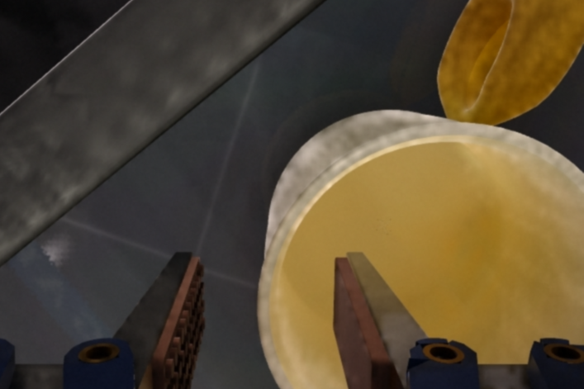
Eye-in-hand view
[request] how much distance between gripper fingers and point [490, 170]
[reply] 9.7 cm
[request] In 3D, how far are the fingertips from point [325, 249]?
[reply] 7.1 cm
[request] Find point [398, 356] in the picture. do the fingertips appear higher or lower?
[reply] higher
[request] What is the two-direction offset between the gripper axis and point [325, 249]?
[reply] 2.1 cm to the right and 1.0 cm down
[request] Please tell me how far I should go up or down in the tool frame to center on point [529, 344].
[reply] 2.4 cm down
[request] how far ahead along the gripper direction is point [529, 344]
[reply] 1.8 cm
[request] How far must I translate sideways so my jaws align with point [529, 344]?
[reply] 7.7 cm to the right
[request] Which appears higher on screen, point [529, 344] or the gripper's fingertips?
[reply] the gripper's fingertips
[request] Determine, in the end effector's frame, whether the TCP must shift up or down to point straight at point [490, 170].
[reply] up
